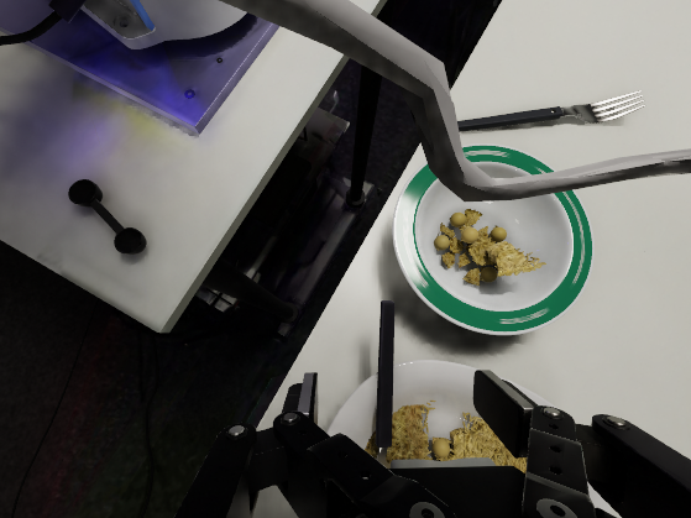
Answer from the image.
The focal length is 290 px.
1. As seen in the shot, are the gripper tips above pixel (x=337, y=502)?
Yes.
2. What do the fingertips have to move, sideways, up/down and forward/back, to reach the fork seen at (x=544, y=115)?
18.9 centimetres to the right, 20.9 centimetres up and 16.7 centimetres forward.
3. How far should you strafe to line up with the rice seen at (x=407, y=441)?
For the rice seen at (x=407, y=441): 2.7 centimetres to the right.
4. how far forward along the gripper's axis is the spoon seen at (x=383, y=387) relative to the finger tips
Approx. 5.0 centimetres.
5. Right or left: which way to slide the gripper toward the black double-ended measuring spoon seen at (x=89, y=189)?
I'd say left.
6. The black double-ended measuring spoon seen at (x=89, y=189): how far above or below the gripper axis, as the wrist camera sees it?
Just 12.4 centimetres up.
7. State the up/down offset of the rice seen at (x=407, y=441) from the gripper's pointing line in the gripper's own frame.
8.7 centimetres down in the tool frame.
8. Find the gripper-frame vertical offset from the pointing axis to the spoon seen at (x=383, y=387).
I'd say 3.1 centimetres down.
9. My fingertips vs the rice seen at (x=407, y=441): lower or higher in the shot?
The fingertips are higher in the shot.
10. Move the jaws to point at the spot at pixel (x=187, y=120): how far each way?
Correction is 17.1 centimetres to the left and 19.0 centimetres up.
